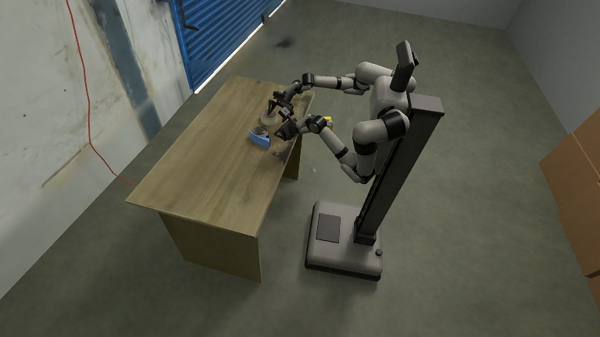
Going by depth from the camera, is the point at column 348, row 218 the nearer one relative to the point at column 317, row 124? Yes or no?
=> No.
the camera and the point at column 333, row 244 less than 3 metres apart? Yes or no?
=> Yes.
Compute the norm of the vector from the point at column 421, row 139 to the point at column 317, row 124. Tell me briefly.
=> My estimate is 0.428 metres.
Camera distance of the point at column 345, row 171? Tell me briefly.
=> Its depth is about 1.199 metres.
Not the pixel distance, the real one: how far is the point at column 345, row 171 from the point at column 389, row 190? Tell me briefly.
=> Around 0.338 metres.
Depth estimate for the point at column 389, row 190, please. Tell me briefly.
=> Around 1.399 metres.
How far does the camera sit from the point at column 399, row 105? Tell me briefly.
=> Roughly 0.991 metres from the viewpoint.
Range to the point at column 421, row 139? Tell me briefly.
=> Somewhere near 1.136 metres.
